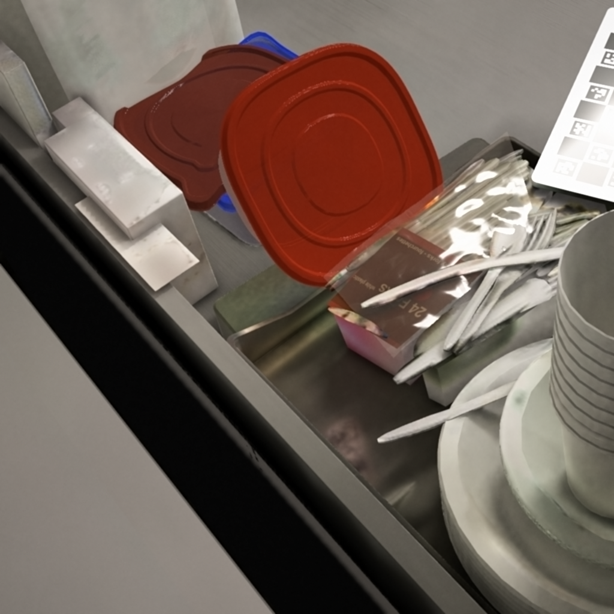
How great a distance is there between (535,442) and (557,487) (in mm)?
29

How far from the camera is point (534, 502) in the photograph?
1.670ft

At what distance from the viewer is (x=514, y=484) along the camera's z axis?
51.8 cm

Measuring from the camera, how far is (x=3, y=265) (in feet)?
7.142

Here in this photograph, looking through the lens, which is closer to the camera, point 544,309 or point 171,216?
point 544,309

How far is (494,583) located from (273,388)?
197 millimetres

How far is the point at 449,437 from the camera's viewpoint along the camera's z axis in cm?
56.9

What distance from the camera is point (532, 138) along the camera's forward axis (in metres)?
0.854

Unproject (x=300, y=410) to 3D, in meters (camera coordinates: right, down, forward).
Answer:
(-0.005, 0.074, 0.665)

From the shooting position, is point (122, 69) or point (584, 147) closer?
point (584, 147)

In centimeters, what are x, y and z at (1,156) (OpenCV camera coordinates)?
(-30.4, -14.9, 92.0)

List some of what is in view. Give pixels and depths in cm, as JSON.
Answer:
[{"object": "container", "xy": [165, 240], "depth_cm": 70.2}, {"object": "white plastic fork", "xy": [541, 289], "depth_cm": 62.4}]

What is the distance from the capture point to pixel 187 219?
73.1 centimetres

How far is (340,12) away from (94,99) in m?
0.341

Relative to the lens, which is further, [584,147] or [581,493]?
[584,147]

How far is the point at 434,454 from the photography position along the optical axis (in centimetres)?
62.6

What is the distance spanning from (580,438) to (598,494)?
70 mm

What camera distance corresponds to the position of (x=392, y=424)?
0.646 metres
